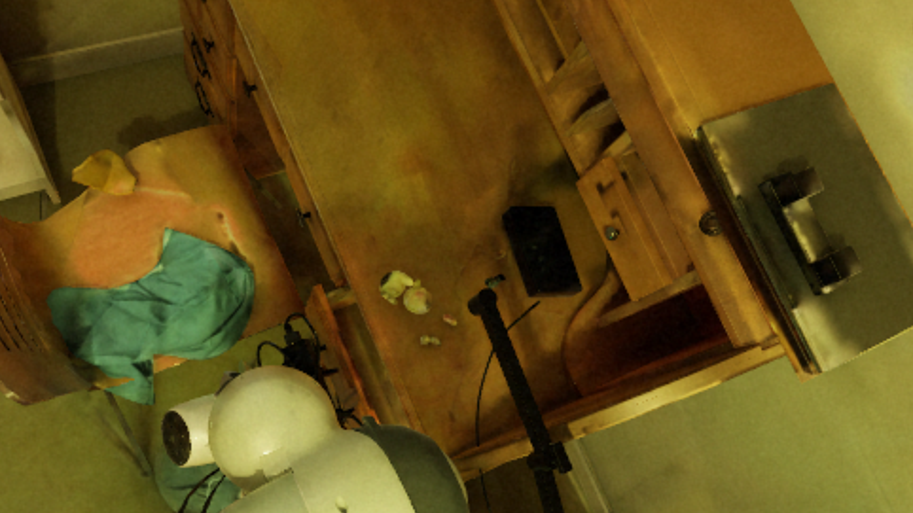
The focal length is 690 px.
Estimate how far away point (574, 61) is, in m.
0.997
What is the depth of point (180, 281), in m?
1.341
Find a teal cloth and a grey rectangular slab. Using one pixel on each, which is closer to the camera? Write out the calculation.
Teal cloth: at (203, 277), depth ≈ 136.2 cm
Grey rectangular slab: at (779, 175), depth ≈ 77.2 cm
Compare the depths: 77.2 < 136.2
Closer: grey rectangular slab
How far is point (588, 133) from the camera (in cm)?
108.3
